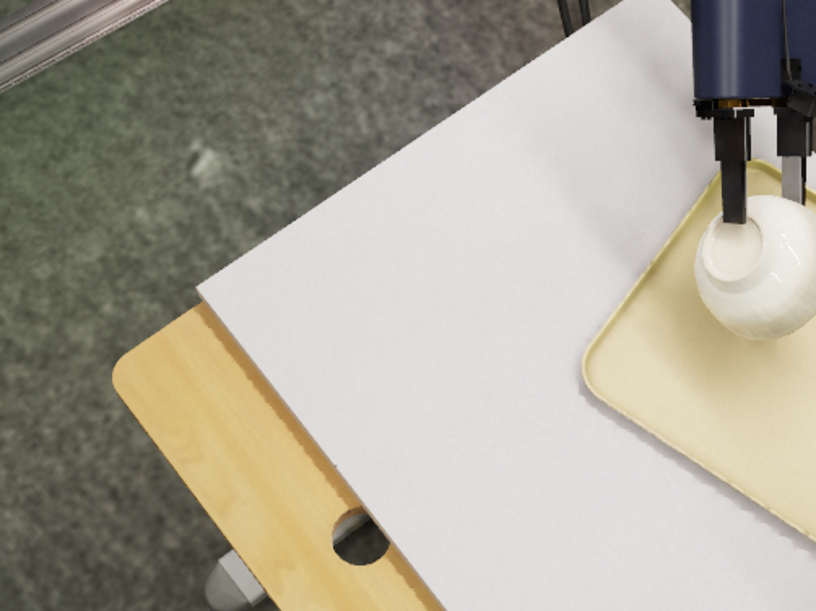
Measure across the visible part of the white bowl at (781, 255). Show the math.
Actual span: about 10.9 cm
Opposite edges: (716, 217), (814, 315)
Span in the image = sqrt((814 - 716)^2 + (315 - 217)^2) = 139 px
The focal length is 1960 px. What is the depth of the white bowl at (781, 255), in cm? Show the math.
Distance from the camera = focal length * actual span / span in the image = 1960 * 10.9 / 139 = 153.7 cm
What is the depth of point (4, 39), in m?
2.40
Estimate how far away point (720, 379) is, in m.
1.62
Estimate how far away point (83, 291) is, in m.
2.29
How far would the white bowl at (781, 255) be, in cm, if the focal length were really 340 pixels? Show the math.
Distance from the camera = focal length * actual span / span in the image = 340 * 10.9 / 139 = 26.7 cm
